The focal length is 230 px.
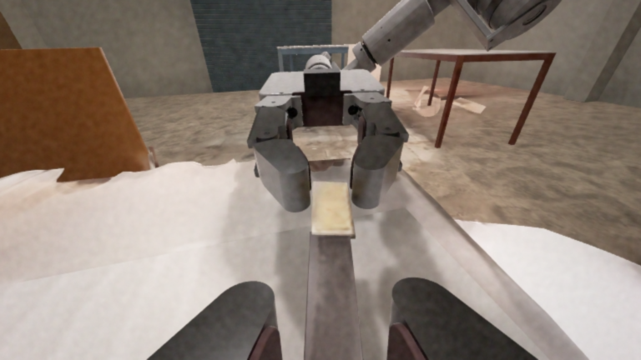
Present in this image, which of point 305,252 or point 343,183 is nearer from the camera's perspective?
point 343,183

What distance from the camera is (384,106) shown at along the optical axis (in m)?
0.225

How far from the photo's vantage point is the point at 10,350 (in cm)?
14.6

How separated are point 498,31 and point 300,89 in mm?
324

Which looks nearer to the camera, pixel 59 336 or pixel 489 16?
pixel 59 336

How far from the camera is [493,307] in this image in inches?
6.42

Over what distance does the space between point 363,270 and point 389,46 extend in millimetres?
432

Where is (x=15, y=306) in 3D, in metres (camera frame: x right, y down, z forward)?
(-0.232, 0.096, 0.171)

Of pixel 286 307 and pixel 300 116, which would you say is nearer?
pixel 286 307

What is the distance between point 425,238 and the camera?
22.1 cm

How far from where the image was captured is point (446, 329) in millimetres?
65

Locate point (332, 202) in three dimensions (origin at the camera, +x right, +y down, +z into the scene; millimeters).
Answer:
(8, 15, 158)

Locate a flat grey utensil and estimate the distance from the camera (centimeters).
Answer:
[330, 234], 13.2 centimeters

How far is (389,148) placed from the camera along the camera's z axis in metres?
0.158

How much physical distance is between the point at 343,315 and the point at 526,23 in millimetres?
500

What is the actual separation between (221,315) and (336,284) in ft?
0.170

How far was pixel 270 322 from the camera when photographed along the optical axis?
7.4 centimetres

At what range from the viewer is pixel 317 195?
0.165 m
